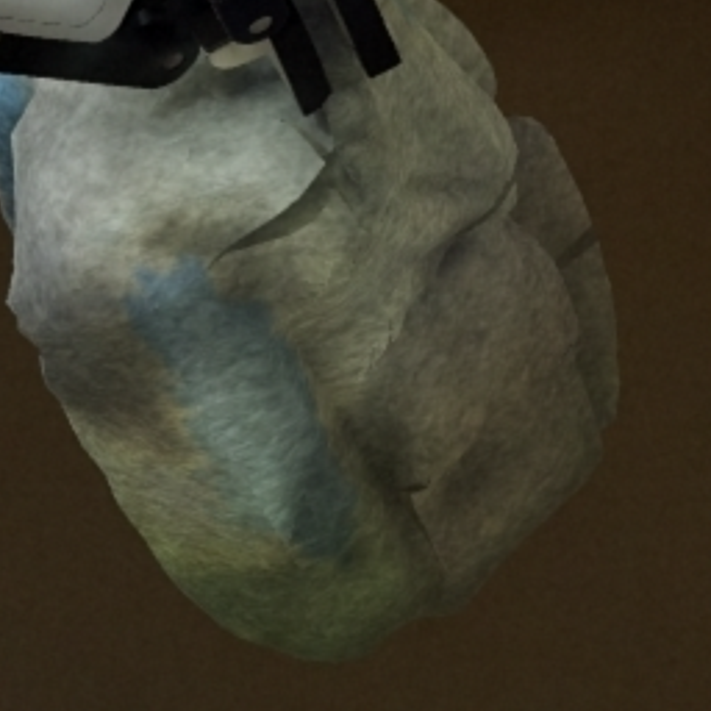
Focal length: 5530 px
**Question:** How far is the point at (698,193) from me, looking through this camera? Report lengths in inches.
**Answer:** It's 54.6 inches away.

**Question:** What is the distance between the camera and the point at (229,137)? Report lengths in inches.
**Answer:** That's 41.7 inches.

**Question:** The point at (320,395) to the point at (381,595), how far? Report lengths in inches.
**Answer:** I'd say 2.0 inches.

